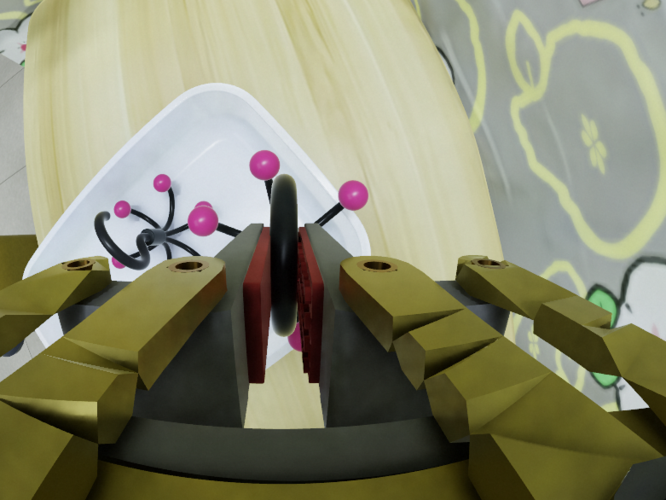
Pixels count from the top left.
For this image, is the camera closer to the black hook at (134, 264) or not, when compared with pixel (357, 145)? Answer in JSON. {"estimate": true}
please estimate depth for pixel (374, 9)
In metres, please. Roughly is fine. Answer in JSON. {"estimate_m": 0.33}
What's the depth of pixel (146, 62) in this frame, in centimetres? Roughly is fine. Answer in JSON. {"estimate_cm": 31}
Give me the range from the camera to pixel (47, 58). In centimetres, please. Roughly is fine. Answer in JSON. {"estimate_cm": 28}
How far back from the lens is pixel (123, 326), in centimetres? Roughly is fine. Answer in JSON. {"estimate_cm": 2}
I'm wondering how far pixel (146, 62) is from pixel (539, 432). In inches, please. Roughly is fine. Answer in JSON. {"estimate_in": 18}
